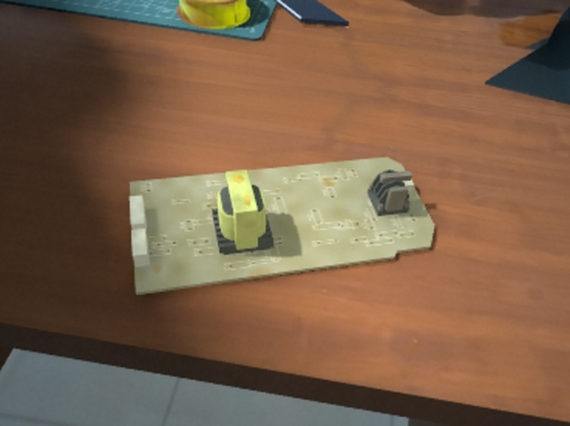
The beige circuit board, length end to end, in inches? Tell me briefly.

I'd guess 5.2 inches.

